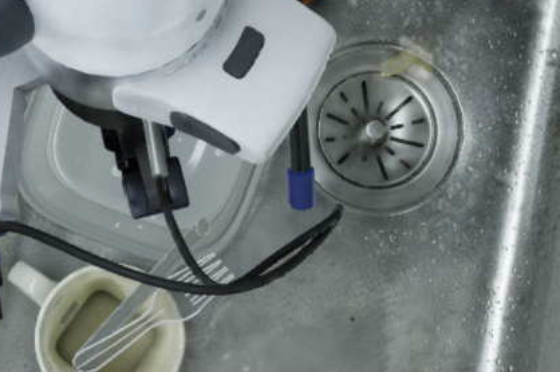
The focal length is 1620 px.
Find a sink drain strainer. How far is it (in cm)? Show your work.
Position in the image: (389, 143)
Edges: (375, 73), (375, 187)
Span in pixels = 187 - 73 = 114 px
Actual span ≈ 8.1 cm
Distance from the camera = focal length * actual span / span in pixels = 1620 * 8.1 / 114 = 115.1 cm
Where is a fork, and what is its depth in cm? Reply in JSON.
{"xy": [107, 347], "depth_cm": 104.4}
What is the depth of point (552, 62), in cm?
113.2
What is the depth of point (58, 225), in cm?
111.1
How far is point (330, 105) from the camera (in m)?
1.145
